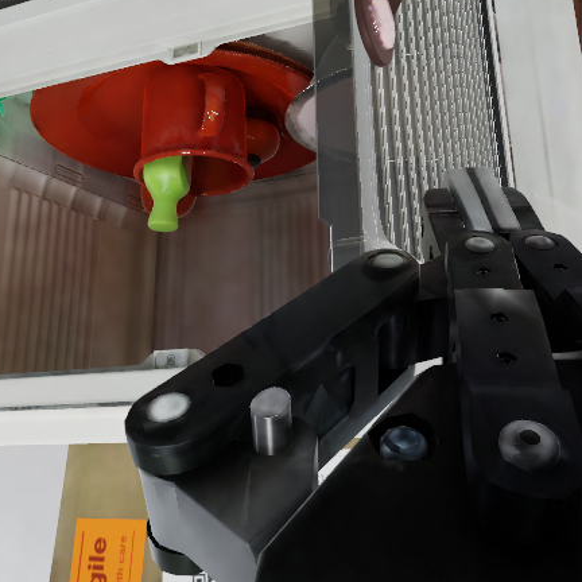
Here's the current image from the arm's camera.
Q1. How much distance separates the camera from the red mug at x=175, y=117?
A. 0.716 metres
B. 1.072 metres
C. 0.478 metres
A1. C

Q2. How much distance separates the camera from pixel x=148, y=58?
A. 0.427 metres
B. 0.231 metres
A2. A

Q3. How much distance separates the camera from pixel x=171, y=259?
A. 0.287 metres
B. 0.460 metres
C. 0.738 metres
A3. C

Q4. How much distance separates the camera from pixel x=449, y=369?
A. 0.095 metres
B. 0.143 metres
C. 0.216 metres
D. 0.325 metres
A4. A

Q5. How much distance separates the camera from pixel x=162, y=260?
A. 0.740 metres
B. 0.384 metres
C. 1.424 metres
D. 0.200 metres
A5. A

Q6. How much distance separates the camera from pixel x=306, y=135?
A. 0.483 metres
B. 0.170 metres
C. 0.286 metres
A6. A

